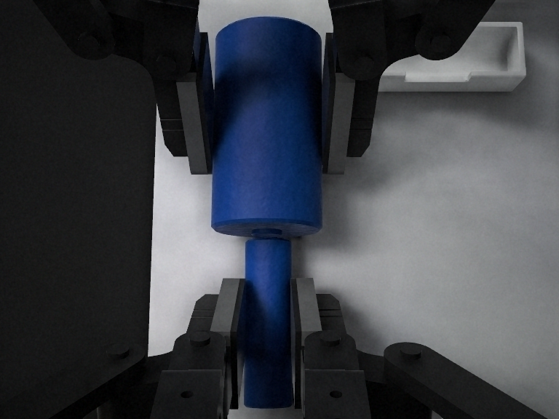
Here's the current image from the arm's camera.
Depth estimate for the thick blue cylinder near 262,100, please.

188 millimeters.

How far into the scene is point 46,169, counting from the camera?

225 millimeters.

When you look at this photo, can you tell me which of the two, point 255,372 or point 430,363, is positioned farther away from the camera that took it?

Point 255,372.

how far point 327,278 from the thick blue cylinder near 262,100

61 millimeters.

